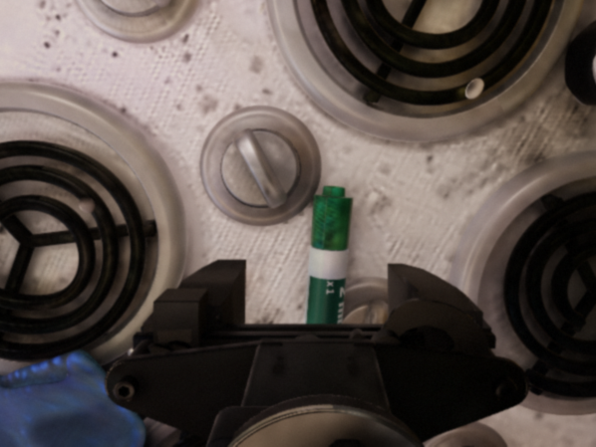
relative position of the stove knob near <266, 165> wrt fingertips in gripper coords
Left: 21 millimeters, up: 45 millimeters, forward: 37 millimeters.
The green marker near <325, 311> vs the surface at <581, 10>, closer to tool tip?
The green marker near <325, 311>.
